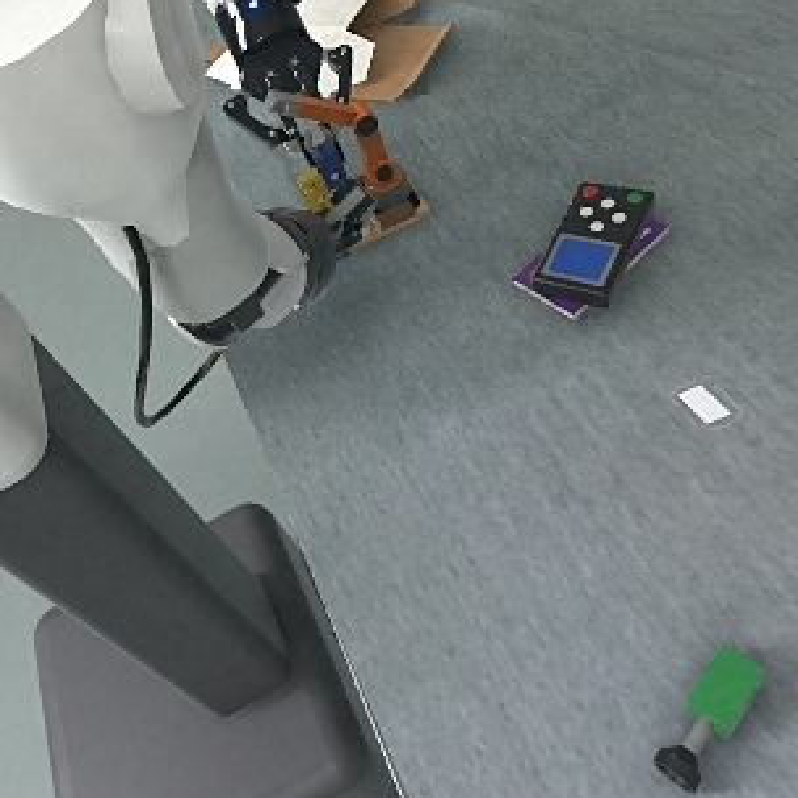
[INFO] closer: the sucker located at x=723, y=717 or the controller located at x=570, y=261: The sucker.
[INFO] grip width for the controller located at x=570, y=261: 61 millimeters.
